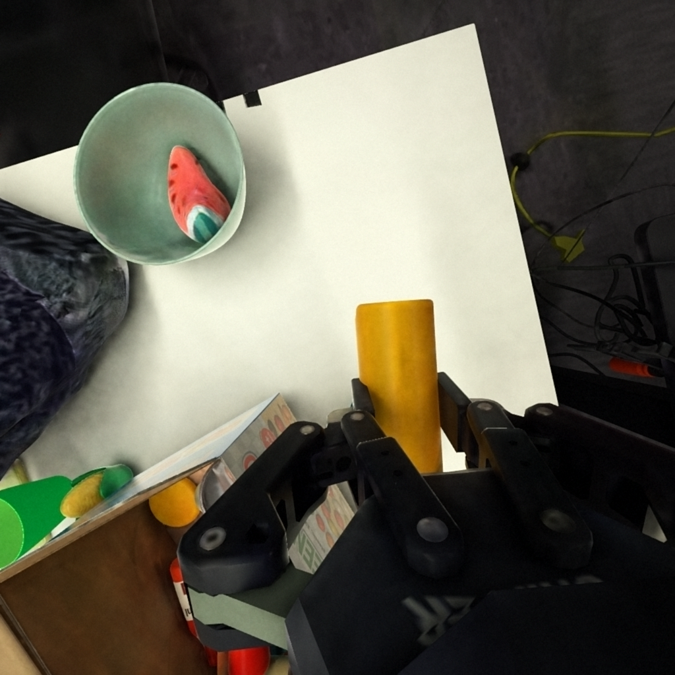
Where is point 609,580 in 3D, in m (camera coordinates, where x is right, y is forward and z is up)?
(0.050, 0.063, -0.045)

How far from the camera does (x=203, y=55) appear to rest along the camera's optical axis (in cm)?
119.9

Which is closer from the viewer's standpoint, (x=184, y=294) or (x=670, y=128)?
(x=184, y=294)

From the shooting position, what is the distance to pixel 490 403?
12.8 centimetres

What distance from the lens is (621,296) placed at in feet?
2.037

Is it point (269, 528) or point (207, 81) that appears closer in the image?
point (269, 528)

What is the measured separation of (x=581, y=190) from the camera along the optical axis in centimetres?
107.3

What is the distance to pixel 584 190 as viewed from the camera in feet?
3.516

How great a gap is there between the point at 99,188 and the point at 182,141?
3.82 inches

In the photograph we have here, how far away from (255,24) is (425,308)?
4.939 feet

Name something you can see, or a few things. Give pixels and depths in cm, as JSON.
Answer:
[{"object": "watermelon slice", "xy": [207, 218], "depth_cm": 30.6}]

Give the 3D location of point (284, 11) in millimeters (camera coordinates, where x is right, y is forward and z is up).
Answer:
(-179, 1164, 1099)

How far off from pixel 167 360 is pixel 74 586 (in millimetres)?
221

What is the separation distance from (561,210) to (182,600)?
4.289 ft

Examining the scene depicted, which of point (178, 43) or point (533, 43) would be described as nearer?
point (533, 43)

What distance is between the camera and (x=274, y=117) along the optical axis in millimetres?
394

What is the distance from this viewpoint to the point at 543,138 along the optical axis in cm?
107.0

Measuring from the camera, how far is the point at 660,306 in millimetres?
398
